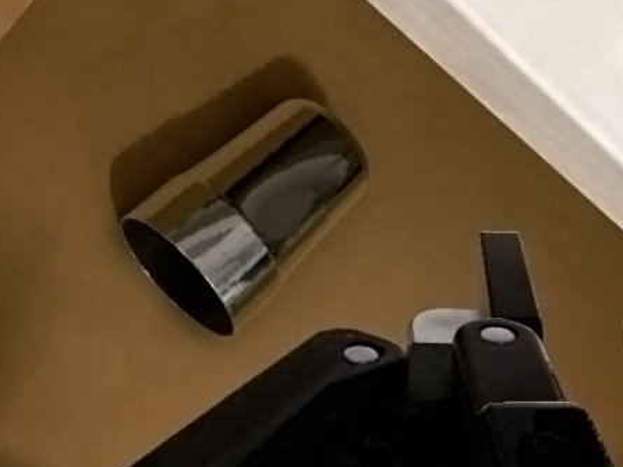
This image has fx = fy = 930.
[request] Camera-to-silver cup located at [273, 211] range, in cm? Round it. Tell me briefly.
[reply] Close to 40 centimeters.
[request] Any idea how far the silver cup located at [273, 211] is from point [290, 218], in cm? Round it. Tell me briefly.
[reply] 1 centimeter or so.
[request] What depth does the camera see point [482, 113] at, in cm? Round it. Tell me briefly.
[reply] 52 centimeters.
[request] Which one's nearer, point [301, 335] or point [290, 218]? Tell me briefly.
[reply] Point [290, 218], by the look of it.
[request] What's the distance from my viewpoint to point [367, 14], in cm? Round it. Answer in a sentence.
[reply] It's 48 centimeters away.
